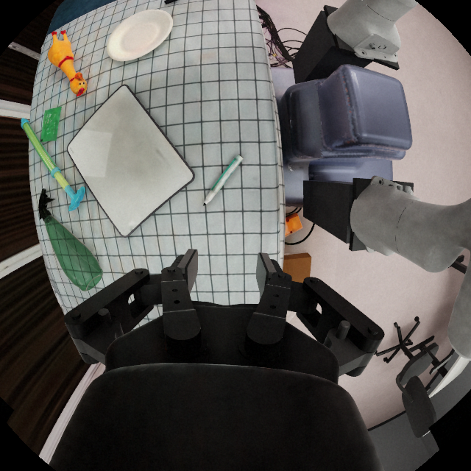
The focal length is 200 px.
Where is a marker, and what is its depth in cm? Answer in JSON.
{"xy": [222, 182], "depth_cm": 38.3}
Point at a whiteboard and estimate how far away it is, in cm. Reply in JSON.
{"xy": [124, 140], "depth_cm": 36.2}
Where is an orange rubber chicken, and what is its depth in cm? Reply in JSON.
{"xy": [78, 81], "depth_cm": 28.0}
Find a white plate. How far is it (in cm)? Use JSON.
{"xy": [121, 44], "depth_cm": 28.8}
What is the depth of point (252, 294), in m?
0.469
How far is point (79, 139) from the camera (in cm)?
35.3
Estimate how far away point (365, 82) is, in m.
0.300
